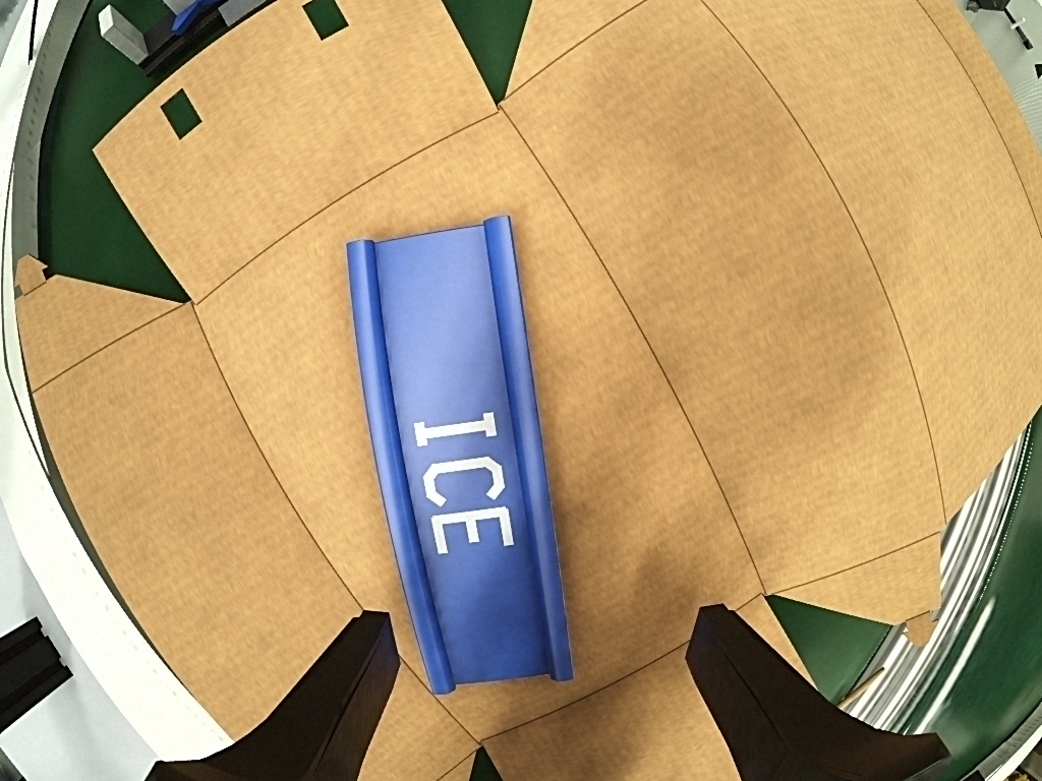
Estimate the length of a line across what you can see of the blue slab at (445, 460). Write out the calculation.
Physical span ≈ 6.2 cm
Edges: (376, 470), (543, 447)
Span in pixels = √((543 - 376)² + (470 - 447)²) = 169 px
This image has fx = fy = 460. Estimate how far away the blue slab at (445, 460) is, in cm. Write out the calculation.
Distance from the camera = focal length × physical span / span in pixels = 460 × 6.2 / 169 = 16.9 cm
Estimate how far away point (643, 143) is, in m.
0.15
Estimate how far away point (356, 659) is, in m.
0.09
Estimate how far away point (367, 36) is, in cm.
13.8
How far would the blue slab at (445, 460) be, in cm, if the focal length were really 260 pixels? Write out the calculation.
Distance from the camera = focal length × physical span / span in pixels = 260 × 6.2 / 169 = 9.5 cm
